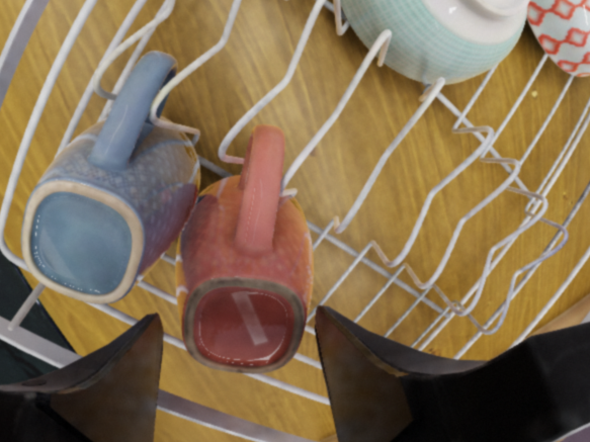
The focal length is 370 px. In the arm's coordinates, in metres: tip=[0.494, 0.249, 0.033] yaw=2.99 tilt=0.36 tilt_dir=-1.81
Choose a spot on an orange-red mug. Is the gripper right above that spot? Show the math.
Orange-red mug: pixel (264, 239)
Going straight down, the gripper lands at: (230, 212)
Offset right in the image ≈ 0.011 m
Offset up in the image ≈ 0.025 m, ignoring height (the point only appears below the landing spot because of the viewpoint)
Image right, in the arm's axes = (cos(yaw), sin(yaw)) = (cos(2.99), sin(2.99)) = (-0.989, 0.151)
Image up, in the arm's axes = (-sin(yaw), cos(yaw)) = (-0.151, -0.989)
Move = offset right · image right + offset up · image up = 0.011 · (-0.989, 0.151) + 0.025 · (-0.151, -0.989) = (-0.015, -0.023) m
Target = tip + move = (0.494, 0.249) + (-0.015, -0.023) = (0.479, 0.226) m
Length of the move = √((-0.015)² + (-0.023)²) = 0.027 m
Lined up (within 0.02 m)? 0.027 ≥ 0.02, so no
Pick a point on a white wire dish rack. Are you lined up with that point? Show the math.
White wire dish rack: pixel (426, 94)
Going straight down, the gripper lands at: (230, 212)
Offset right in the image ≈ 0.101 m
Offset up in the image ≈ 0.076 m
Image right, in the arm's axes = (cos(yaw), sin(yaw)) = (cos(2.99), sin(2.99)) = (-0.989, 0.151)
Image up, in the arm's axes = (-sin(yaw), cos(yaw)) = (-0.151, -0.989)
Move = offset right · image right + offset up · image up = 0.101 · (-0.989, 0.151) + 0.076 · (-0.151, -0.989) = (-0.111, -0.060) m
Target = tip + move = (0.494, 0.249) + (-0.111, -0.060) = (0.383, 0.189) m
Length of the move = √((-0.111)² + (-0.060)²) = 0.126 m
Lined up (within 0.02 m)? 0.126 ≥ 0.02, so no
